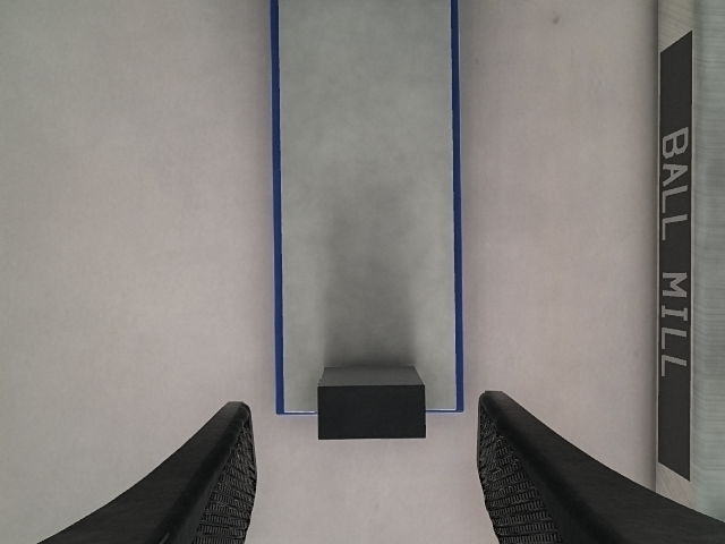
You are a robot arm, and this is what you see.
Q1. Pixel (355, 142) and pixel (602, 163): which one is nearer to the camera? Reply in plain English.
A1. Pixel (355, 142) is in front.

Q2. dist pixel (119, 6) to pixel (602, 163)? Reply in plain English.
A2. Approximately 16.3 cm.

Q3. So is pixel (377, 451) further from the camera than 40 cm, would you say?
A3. Nope

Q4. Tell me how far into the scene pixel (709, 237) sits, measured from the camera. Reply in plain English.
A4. It's roughly 14.8 cm from the lens.

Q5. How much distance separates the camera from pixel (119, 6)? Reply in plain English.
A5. Depth: 16.8 cm.

